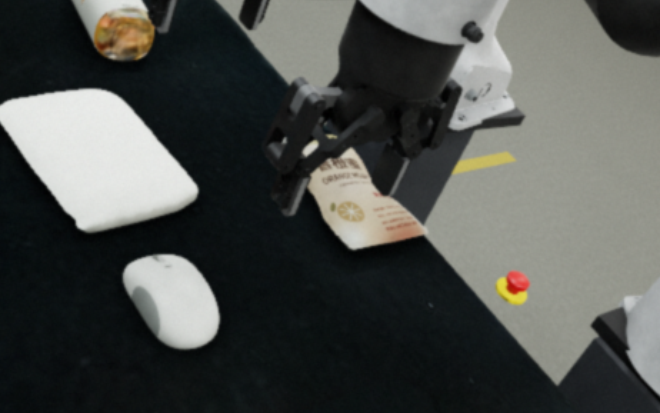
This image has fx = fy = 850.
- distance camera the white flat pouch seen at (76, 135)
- Roughly 84 cm.
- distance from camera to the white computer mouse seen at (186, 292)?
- Its depth is about 71 cm.
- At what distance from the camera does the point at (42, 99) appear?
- Depth: 86 cm.
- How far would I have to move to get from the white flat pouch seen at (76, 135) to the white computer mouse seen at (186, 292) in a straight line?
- Approximately 23 cm.
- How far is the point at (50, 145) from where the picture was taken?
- Maybe 81 cm.
